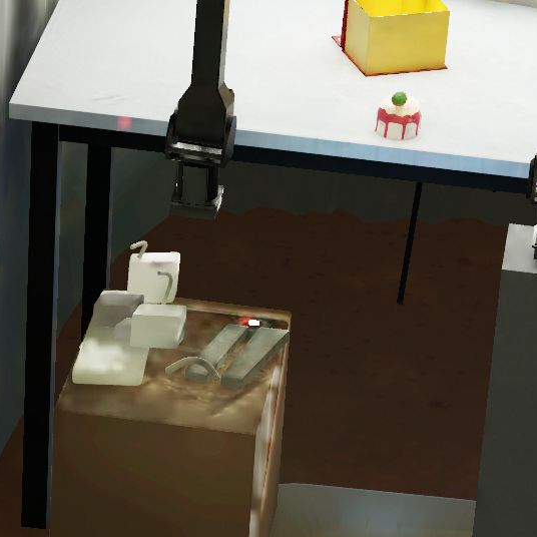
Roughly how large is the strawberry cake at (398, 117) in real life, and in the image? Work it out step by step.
True size ~ 7.0 cm
Opposite edges: (395, 140), (403, 93)
Size in the image = sqrt((403 - 395)**2 + (140 - 93)**2) = 48 px
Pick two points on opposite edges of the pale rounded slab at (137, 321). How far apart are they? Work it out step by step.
True size ~ 13.1 cm
Opposite edges: (94, 307), (183, 336)
Size in the image = sqrt((183 - 94)**2 + (336 - 307)**2) = 94 px
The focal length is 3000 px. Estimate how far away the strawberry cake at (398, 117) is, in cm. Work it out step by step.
Depth = focal length * true size / size in the image = 3000 * 7.0 / 48 = 437.5 cm
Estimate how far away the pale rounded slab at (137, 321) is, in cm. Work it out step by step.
Depth = focal length * true size / size in the image = 3000 * 13.1 / 94 = 418.1 cm
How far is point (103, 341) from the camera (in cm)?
414.9
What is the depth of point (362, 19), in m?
4.584
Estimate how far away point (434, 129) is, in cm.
445.2
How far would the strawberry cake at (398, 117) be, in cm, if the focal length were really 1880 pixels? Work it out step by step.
Depth = focal length * true size / size in the image = 1880 * 7.0 / 48 = 274.2 cm
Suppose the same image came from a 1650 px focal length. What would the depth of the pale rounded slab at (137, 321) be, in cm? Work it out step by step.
Depth = focal length * true size / size in the image = 1650 * 13.1 / 94 = 229.9 cm
